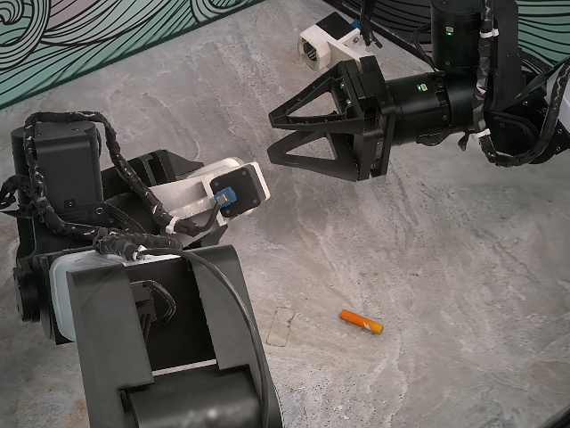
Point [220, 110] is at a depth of 5.6 feet.
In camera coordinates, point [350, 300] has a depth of 4.8 feet.
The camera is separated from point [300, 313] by 4.7 feet.
